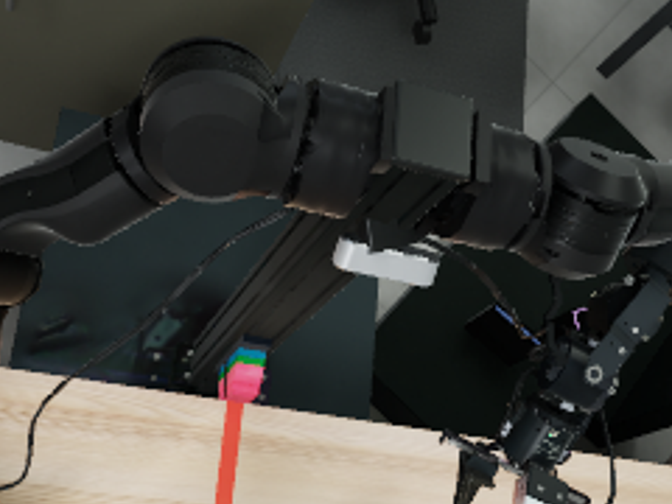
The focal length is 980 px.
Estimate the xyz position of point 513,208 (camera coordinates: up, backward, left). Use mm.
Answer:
(33, -748, -137)

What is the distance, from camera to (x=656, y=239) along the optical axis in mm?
855

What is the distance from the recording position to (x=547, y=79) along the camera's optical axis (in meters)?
2.486

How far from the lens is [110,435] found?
1100 millimetres

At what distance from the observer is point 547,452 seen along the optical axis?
90.4 cm

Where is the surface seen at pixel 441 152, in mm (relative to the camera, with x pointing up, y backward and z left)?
(71, -711, -77)

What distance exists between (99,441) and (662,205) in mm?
649

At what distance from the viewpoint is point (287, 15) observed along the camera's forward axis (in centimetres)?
146.6

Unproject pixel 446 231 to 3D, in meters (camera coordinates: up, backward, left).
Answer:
(0.016, -0.780, -0.089)

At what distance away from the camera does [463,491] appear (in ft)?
3.039

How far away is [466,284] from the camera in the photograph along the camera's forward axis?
6.750 feet

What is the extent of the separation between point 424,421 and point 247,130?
1326 millimetres

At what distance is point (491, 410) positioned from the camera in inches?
77.63

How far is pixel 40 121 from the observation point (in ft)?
6.031
